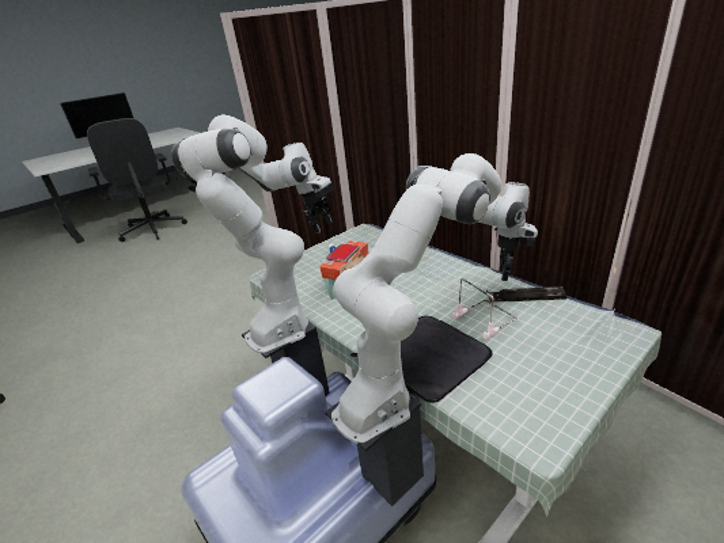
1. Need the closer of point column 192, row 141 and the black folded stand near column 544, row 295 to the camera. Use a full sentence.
Between point column 192, row 141 and the black folded stand near column 544, row 295, the one that comes first in depth is point column 192, row 141.
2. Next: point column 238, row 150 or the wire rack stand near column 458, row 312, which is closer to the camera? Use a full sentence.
When point column 238, row 150 and the wire rack stand near column 458, row 312 are compared by distance to the camera, the closer is point column 238, row 150.
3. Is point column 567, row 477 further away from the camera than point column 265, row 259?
Nope.
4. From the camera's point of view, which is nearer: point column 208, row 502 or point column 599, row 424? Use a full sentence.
Weighing point column 208, row 502 against point column 599, row 424 for camera distance, the nearer is point column 599, row 424.
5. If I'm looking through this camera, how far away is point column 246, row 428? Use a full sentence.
Point column 246, row 428 lies at roughly 1.22 m from the camera.
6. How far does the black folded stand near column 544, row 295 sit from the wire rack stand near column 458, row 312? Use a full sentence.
The wire rack stand near column 458, row 312 and the black folded stand near column 544, row 295 sit about 0.32 m from each other.
